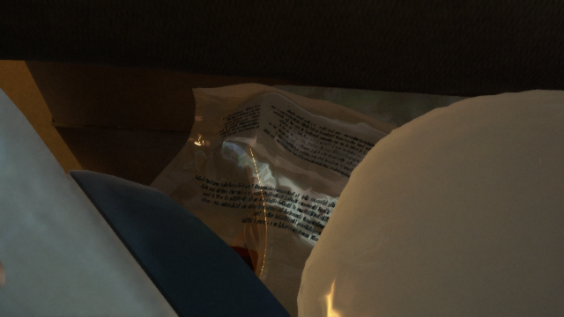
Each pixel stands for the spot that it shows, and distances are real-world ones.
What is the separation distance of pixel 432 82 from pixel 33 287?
0.312 metres

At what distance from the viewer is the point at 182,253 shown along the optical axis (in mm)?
147

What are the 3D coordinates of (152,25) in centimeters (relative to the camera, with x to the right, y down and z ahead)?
(-7.6, -7.7, 36.6)

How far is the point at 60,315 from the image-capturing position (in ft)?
0.385

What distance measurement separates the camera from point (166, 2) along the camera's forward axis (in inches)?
13.86

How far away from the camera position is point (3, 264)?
0.115 meters

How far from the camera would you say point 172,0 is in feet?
1.151

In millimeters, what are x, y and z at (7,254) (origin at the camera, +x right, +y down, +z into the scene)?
(-51, 18, 116)

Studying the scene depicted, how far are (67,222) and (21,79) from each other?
100.8cm

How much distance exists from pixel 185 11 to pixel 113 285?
0.254 meters

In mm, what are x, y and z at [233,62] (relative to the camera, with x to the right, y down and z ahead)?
(-30, -59, 389)

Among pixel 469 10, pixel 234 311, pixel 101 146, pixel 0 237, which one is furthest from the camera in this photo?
pixel 101 146

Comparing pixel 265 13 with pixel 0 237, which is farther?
pixel 265 13

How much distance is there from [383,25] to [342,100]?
6.2 centimetres

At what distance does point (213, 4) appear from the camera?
0.352m

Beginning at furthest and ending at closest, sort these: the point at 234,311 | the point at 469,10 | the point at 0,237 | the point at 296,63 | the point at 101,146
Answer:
1. the point at 101,146
2. the point at 296,63
3. the point at 469,10
4. the point at 234,311
5. the point at 0,237

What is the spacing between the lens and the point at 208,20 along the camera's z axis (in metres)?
0.361

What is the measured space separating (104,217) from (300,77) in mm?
267

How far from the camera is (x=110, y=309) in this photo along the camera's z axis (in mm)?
123

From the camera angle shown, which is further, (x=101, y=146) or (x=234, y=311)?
(x=101, y=146)

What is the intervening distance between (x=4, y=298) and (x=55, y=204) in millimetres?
25

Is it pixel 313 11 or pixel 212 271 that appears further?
pixel 313 11

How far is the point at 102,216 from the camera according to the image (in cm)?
14.8
